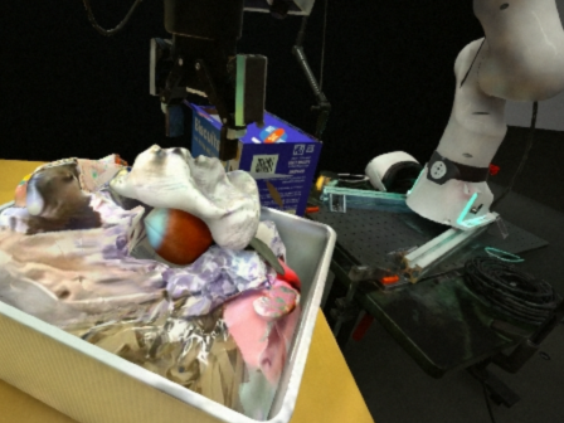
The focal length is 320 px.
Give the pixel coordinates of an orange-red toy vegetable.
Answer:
[174, 241]

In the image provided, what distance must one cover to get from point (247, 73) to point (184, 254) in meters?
0.20

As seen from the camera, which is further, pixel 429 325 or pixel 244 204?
pixel 429 325

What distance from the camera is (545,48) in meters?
0.57

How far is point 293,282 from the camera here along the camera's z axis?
1.321 feet

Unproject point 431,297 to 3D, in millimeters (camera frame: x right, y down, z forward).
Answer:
(275, 163, 624)

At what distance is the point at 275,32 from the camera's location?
6.711 ft

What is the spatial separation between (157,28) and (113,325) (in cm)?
206.6

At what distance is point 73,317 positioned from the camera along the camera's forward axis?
30.5cm

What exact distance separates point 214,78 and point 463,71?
642mm

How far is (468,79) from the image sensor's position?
2.349ft

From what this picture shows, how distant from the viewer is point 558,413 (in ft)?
4.44

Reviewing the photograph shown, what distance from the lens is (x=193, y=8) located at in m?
0.27

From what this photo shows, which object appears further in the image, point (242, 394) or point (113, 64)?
point (113, 64)

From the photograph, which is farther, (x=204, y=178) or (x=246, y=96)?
(x=204, y=178)

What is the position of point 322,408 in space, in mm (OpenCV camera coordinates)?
(47, 241, 387)

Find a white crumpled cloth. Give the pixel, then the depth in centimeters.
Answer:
(202, 190), 35.6 centimeters

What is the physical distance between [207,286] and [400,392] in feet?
4.14

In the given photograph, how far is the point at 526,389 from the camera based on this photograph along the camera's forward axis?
142.2cm
